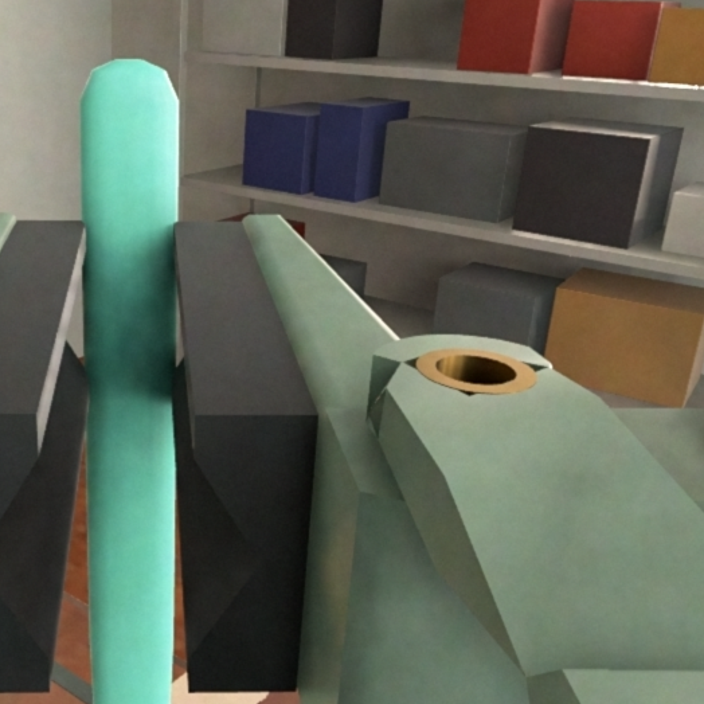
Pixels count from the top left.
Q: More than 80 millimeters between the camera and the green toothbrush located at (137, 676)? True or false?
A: true
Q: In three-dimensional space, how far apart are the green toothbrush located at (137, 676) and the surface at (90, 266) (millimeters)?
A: roughly 56 millimeters
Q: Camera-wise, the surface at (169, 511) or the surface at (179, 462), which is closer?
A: the surface at (179, 462)
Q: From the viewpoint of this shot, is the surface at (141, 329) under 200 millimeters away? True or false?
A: true
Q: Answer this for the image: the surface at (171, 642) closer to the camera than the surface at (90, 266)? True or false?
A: false
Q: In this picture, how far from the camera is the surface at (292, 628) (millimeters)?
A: roughly 62 millimeters
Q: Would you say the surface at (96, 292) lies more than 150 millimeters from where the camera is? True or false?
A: false
